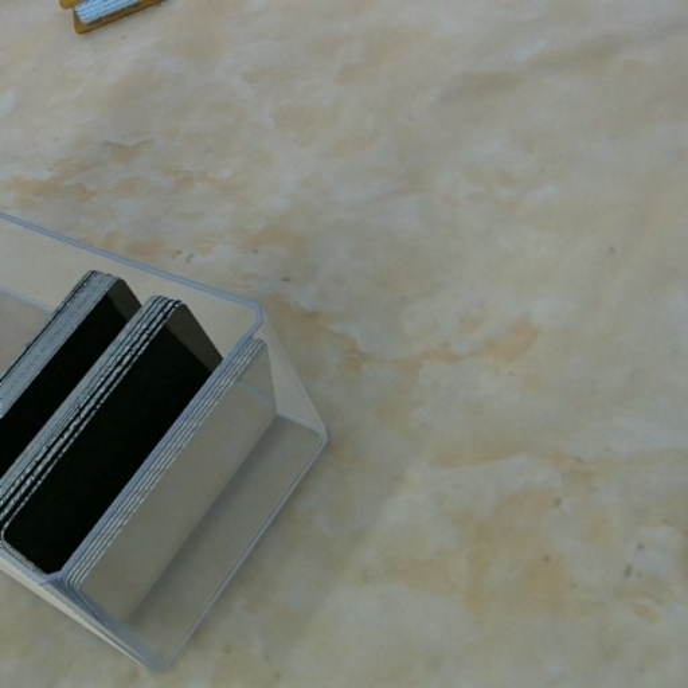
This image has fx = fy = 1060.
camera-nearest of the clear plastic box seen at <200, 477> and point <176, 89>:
clear plastic box seen at <200, 477>
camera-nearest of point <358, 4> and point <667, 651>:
point <667, 651>
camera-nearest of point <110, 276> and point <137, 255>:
point <110, 276>
